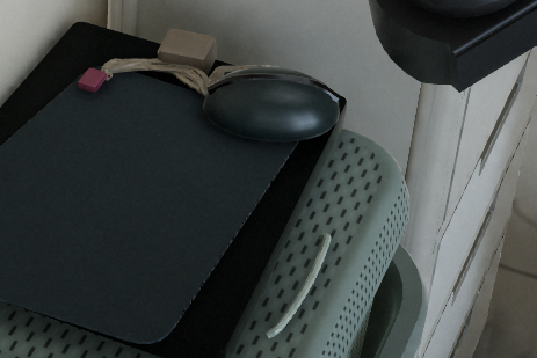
Would the computer mouse at <278, 99> go between two walls 0.033 m apart?

No

length the computer mouse at <278, 99> please
Give it in meters.

0.10 m

